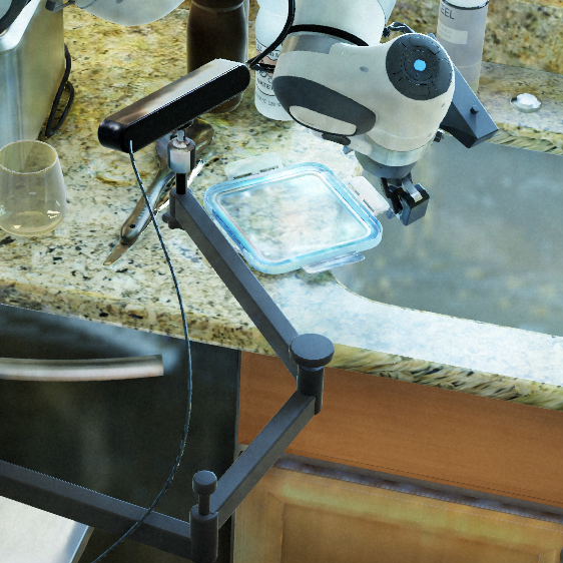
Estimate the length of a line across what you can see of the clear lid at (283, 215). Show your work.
Actual size: about 21.4 cm
Endpoints: (203, 199), (381, 236)
Size in pixels = sqrt((381 - 203)^2 + (236 - 199)^2) = 182 px
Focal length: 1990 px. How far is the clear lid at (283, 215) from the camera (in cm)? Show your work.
Distance from the camera = focal length * actual size / size in pixels = 1990 * 21.4 / 182 = 234.0 cm
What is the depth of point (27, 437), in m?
2.40
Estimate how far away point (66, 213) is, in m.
2.29
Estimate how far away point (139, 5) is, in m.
1.86
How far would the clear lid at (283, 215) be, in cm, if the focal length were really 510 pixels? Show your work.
Distance from the camera = focal length * actual size / size in pixels = 510 * 21.4 / 182 = 60.0 cm
